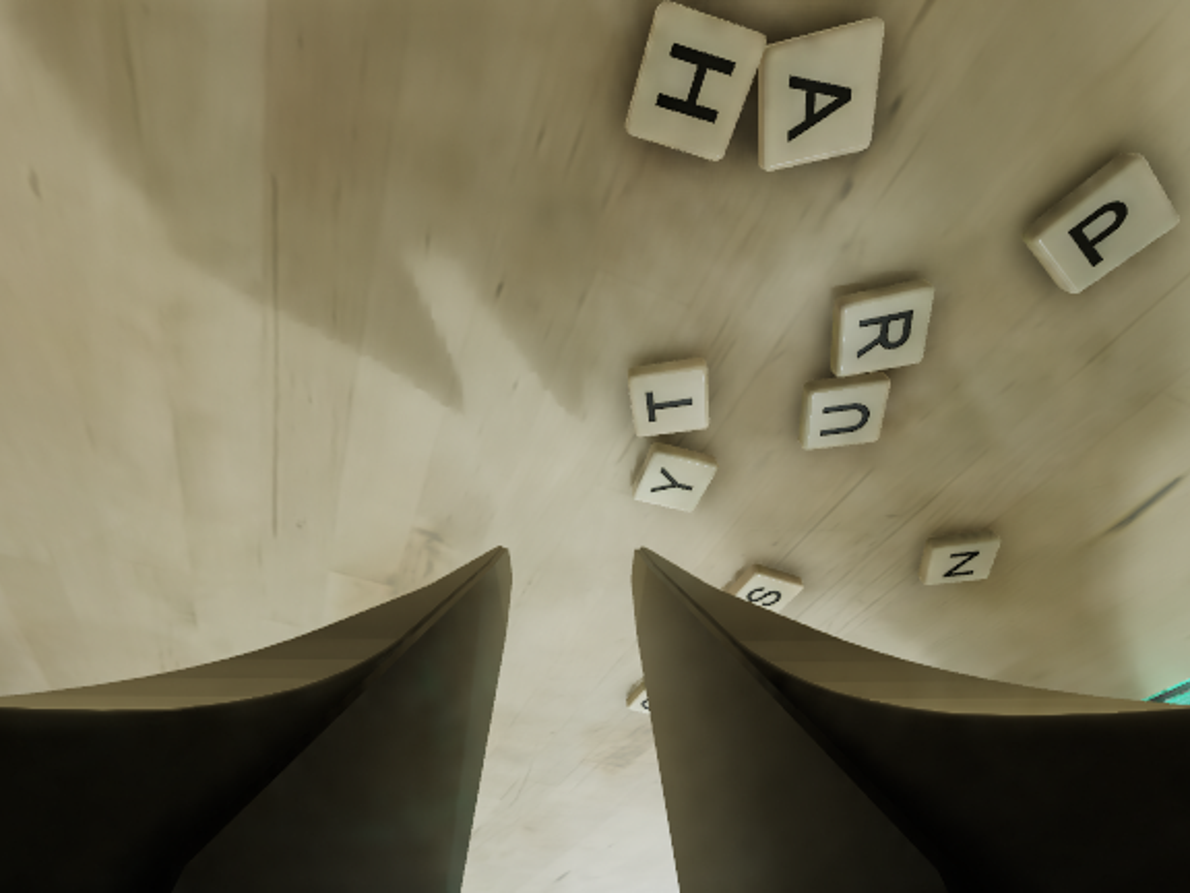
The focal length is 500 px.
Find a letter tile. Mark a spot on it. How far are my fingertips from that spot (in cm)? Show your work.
Where the fingertips would meet: pixel (571, 563), depth ≈ 11.4 cm
Letter tile: pixel (798, 112), depth ≈ 8.9 cm
Ahead = object depth - fingertip depth = 8.9 - 11.4 = -2.5 cm
Right of the fingertips ≈ 4.0 cm
Down from the fingertips ≈ -8.5 cm
Distance = sqrt(ahead^2 + right^2 + down^2) = sqrt((-2.5)^2 + 4.0^2 + (-8.5)^2) = 9.7 cm
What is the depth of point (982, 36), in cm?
8.5
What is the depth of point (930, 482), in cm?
14.4
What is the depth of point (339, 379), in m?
0.131
